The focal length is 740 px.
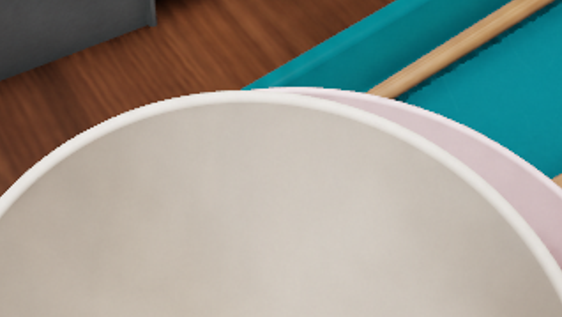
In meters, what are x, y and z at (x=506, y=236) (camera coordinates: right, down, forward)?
(0.028, 0.010, 0.098)

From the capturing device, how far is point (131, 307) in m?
0.132

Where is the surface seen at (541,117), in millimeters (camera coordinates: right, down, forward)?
(73, -12, 222)

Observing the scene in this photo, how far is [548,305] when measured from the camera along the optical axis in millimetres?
93

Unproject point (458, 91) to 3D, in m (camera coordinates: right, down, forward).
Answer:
(0.051, -0.020, 0.225)

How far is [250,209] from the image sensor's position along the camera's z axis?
12.3cm

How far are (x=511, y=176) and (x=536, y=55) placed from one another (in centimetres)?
9.5

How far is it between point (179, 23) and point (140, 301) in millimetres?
126

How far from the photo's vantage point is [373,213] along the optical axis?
11.5 cm

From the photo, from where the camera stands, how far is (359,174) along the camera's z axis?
0.365 ft

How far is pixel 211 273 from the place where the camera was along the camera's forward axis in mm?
137

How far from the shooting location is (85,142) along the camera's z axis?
3.85 inches

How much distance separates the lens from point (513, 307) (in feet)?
0.328

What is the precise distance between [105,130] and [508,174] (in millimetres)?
87

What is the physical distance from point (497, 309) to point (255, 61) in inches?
5.62

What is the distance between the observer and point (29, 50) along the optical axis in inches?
8.51
